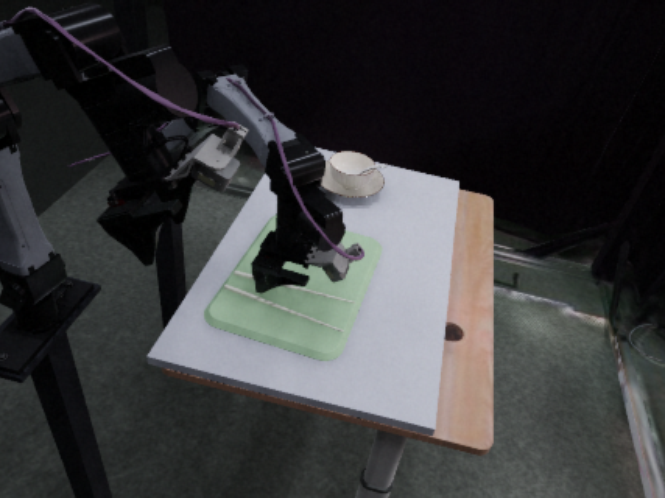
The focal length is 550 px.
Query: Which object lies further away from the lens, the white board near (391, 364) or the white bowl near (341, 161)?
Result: The white bowl.
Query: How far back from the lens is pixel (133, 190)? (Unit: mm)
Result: 643 millimetres.
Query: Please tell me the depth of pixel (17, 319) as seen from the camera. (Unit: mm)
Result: 931 millimetres.
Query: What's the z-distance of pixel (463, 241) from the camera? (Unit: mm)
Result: 1334 millimetres.
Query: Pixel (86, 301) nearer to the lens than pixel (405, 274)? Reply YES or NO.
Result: YES.
